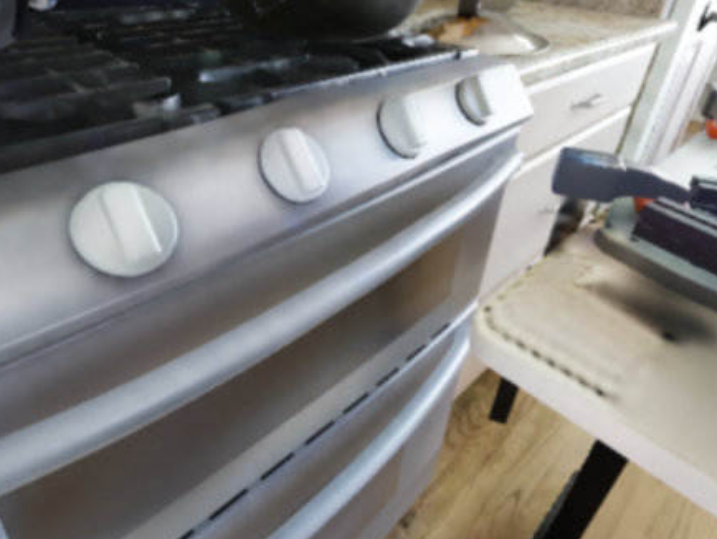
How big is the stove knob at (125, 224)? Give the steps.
Actual size: about 5.6 cm
Opposite edges: (101, 272), (144, 187)
Size in pixels = sqrt((144 - 101)^2 + (272 - 187)^2) = 95 px
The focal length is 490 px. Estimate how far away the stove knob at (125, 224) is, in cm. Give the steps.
Distance = focal length * actual size / size in pixels = 490 * 5.6 / 95 = 28.9 cm
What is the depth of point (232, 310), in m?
0.365
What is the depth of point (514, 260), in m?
1.022
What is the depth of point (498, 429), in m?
1.263
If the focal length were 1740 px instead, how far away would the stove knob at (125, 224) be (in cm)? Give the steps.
Distance = focal length * actual size / size in pixels = 1740 * 5.6 / 95 = 102.6 cm
